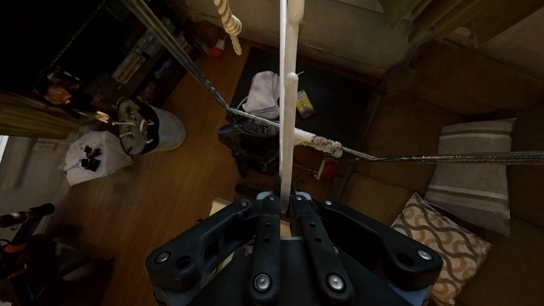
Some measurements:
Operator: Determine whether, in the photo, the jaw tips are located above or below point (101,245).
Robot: above
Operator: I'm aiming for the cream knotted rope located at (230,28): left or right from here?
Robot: left
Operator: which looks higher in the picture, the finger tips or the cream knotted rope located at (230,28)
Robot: the cream knotted rope located at (230,28)
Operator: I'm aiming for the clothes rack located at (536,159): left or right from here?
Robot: right
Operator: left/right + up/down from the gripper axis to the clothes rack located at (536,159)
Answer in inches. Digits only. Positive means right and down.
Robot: [16.9, 0.6]
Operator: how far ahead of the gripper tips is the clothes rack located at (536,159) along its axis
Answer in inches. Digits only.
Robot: 4.4
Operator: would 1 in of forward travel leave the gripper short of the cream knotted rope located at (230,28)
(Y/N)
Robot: Y
